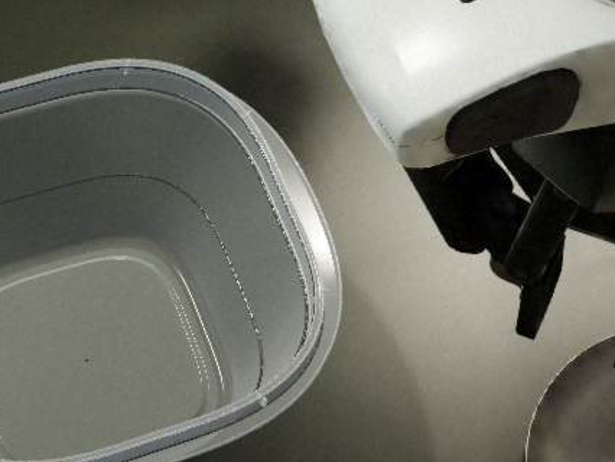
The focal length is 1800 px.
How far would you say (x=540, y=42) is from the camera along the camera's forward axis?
0.39 meters

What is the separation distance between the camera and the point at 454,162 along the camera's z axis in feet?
1.71

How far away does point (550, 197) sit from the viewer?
1.670ft

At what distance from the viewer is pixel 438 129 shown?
398 mm

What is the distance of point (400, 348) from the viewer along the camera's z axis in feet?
2.36

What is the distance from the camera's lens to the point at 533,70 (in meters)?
0.39

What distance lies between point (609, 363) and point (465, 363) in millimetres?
65

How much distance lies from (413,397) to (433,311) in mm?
40

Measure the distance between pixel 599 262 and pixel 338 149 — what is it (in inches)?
4.69

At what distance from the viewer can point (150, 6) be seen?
79.1 centimetres

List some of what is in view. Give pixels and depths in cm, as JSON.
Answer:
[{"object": "clear lunchbox", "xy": [133, 262], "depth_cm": 72.4}, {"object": "metal bowl", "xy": [583, 446], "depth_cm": 68.9}]

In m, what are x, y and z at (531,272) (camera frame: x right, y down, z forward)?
(0.069, 0.013, 0.554)

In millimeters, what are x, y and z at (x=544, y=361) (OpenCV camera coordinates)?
(95, 52, 723)

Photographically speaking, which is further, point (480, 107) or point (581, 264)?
point (581, 264)

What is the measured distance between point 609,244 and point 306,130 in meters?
0.14

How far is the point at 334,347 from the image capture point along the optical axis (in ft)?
2.35
